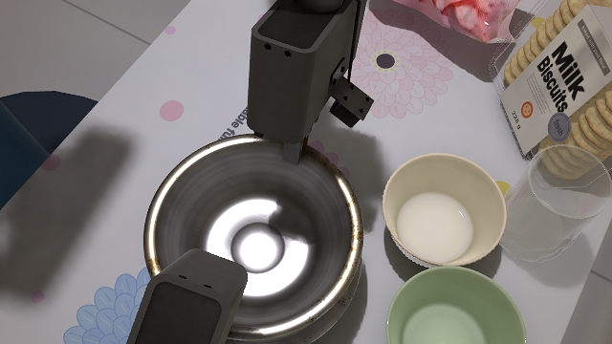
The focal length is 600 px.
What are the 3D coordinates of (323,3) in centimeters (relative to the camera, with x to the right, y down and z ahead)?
(1.2, -11.7, 41.7)

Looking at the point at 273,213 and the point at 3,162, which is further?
the point at 3,162

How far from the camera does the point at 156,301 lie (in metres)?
0.321

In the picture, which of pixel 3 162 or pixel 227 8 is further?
pixel 3 162

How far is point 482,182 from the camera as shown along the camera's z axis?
0.579 m

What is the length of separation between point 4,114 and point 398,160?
610 mm

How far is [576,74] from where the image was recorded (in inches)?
22.50

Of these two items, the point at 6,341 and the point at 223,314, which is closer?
the point at 223,314

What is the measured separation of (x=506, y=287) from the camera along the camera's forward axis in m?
0.581

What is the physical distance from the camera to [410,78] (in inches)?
27.35

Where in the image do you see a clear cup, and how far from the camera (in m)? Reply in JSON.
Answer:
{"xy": [576, 192], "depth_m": 0.561}

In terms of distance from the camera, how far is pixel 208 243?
1.820 feet

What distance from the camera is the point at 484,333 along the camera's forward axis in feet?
1.807

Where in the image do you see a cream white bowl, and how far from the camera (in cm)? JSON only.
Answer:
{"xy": [455, 212], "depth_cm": 61.0}

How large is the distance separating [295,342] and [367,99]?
213 mm

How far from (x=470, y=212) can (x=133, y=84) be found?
0.404m

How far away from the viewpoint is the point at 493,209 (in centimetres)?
56.9

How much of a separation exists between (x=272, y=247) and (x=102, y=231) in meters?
0.187

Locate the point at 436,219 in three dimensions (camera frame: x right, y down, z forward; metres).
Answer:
(0.132, 0.048, 0.608)
